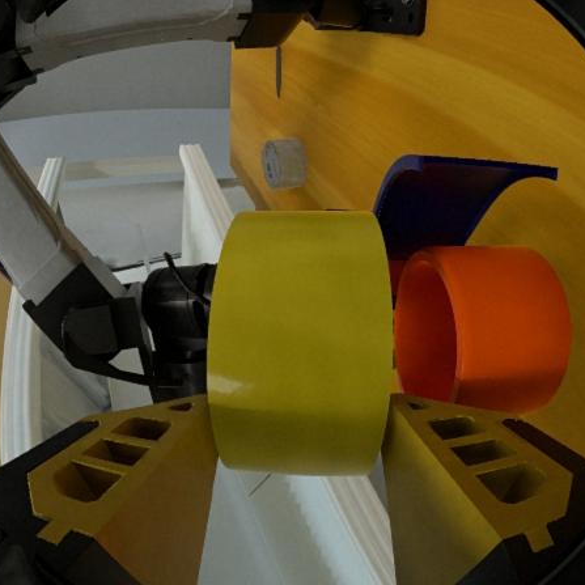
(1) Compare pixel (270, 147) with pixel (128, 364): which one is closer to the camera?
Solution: Pixel (270, 147)
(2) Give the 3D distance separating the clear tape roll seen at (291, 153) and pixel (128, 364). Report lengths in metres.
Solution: Around 0.785 m
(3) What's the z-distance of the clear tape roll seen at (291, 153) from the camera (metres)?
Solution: Around 0.504 m
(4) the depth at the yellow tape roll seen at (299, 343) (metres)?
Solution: Around 0.082 m
